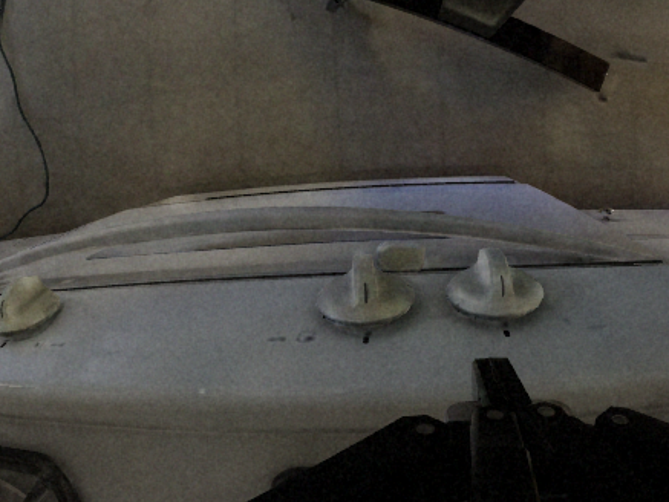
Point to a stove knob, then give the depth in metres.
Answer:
(25, 303), 0.324 metres

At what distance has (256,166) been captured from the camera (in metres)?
1.148

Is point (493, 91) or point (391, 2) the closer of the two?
point (391, 2)

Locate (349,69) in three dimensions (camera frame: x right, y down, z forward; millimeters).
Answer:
(25, -399, 1075)

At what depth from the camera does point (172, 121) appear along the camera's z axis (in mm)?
1151

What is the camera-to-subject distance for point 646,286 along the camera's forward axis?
28.0 cm

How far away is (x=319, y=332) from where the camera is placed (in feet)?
0.912

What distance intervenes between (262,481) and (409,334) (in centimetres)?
11.5

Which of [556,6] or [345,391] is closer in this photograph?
[345,391]

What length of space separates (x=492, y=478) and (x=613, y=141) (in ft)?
3.794

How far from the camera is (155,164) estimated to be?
46.39 inches

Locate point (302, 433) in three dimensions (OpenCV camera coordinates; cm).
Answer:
(-1.8, 9.0, 24.0)

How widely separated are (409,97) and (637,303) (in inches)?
34.92

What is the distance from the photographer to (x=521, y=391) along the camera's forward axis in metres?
0.132

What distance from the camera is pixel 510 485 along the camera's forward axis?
0.265 feet

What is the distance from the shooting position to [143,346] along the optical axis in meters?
0.283

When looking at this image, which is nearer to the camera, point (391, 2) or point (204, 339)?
point (204, 339)

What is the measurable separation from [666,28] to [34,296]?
1.294 metres
